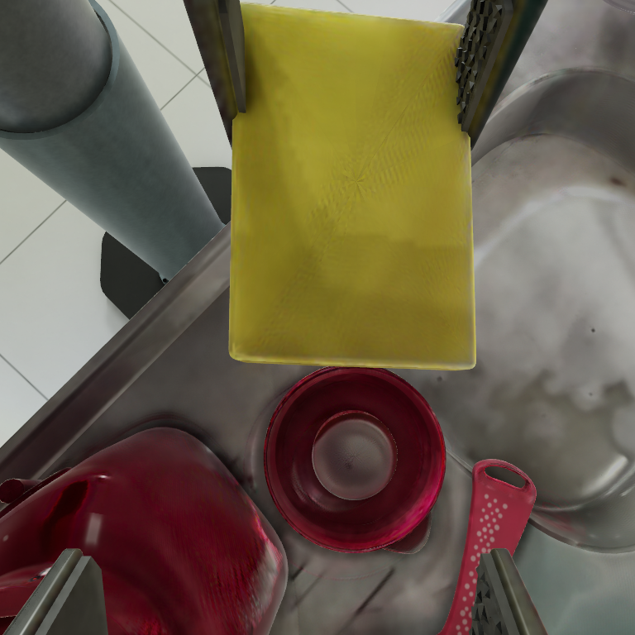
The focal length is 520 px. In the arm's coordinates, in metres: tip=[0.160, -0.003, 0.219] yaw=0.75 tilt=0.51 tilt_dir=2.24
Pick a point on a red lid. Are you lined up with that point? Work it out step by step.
Red lid: pixel (379, 437)
Spot straight below the gripper: (308, 454)
Error right in the picture ≈ 0.051 m
Error up in the picture ≈ 0.014 m
Picture right, in the arm's axes = (cos(yaw), sin(yaw)) = (cos(0.75), sin(0.75)) = (0.732, 0.682)
Picture up, in the arm's axes = (-sin(yaw), cos(yaw)) = (-0.682, 0.732)
Move = error right · picture right + error up · picture up = 0.051 · (0.732, 0.682) + 0.014 · (-0.682, 0.732) = (0.028, 0.045) m
Target = tip + move = (0.160, -0.003) + (0.028, 0.045) = (0.188, 0.042) m
Length of the move = √(0.028² + 0.045²) = 0.053 m
Lined up (within 0.02 m)? 0.053 ≥ 0.02, so no
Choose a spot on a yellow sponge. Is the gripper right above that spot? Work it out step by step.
Yellow sponge: pixel (335, 91)
Spot straight below the gripper: (308, 454)
Error right in the picture ≈ 0.012 m
Error up in the picture ≈ 0.134 m
Picture right, in the arm's axes = (cos(yaw), sin(yaw)) = (cos(0.75), sin(0.75)) = (0.732, 0.682)
Picture up, in the arm's axes = (-sin(yaw), cos(yaw)) = (-0.682, 0.732)
Move = error right · picture right + error up · picture up = 0.012 · (0.732, 0.682) + 0.134 · (-0.682, 0.732) = (-0.083, 0.106) m
Target = tip + move = (0.160, -0.003) + (-0.083, 0.106) = (0.077, 0.103) m
Length of the move = √((-0.083)² + 0.106²) = 0.135 m
Lined up (within 0.02 m)? 0.135 ≥ 0.02, so no
